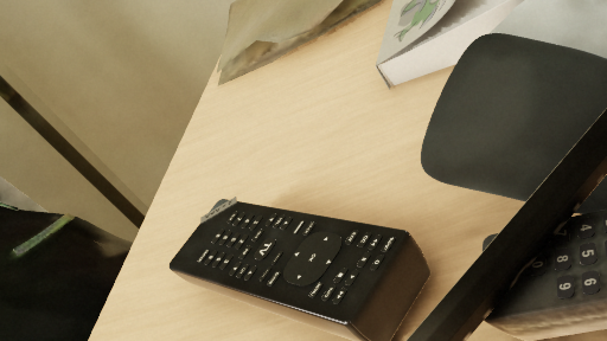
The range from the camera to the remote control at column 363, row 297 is 14 inches.
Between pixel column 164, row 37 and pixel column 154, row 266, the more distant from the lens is pixel column 164, row 37.
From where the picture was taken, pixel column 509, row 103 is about 15 inches away.
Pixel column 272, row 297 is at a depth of 15 inches.
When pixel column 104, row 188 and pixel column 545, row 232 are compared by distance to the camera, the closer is pixel column 545, row 232.
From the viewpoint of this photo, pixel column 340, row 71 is 22 inches away.
